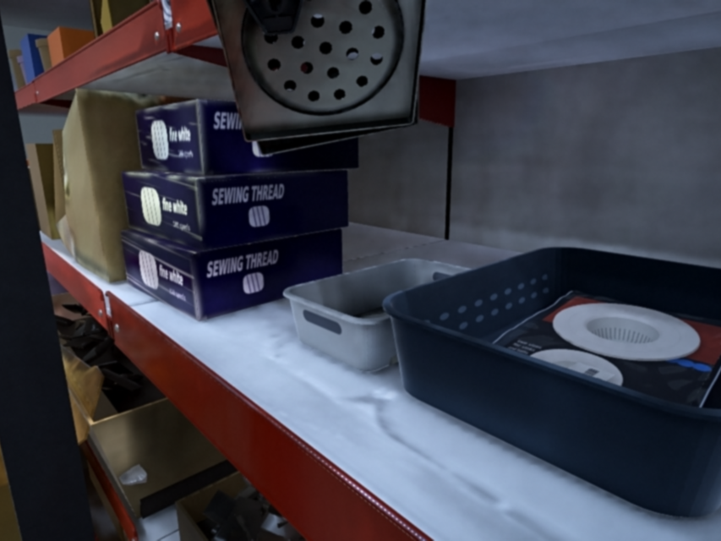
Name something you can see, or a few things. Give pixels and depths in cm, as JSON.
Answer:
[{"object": "square drain grate", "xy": [262, 122], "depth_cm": 26.8}, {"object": "sewing thread box", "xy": [277, 269], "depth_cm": 57.4}]

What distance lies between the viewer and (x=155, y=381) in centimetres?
45.6

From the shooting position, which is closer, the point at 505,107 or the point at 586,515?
the point at 586,515

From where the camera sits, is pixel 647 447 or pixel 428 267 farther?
pixel 428 267

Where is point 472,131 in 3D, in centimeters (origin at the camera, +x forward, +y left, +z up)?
(86.3, -20.3, 25.2)

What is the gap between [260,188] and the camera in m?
0.537

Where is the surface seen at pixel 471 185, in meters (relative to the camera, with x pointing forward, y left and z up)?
(0.884, -0.206, 0.158)

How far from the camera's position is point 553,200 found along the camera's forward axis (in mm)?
769

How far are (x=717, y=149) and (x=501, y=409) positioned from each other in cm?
53.0

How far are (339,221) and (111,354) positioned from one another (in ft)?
1.758

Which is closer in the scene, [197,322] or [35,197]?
[197,322]

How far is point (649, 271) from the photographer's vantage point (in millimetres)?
481

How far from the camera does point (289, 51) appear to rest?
0.235 metres

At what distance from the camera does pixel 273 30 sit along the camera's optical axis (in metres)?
0.221

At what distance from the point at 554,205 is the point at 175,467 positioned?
2.299ft

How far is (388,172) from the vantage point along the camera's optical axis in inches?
41.05

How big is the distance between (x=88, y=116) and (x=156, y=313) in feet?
0.891

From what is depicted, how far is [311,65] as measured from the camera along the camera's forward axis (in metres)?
0.252
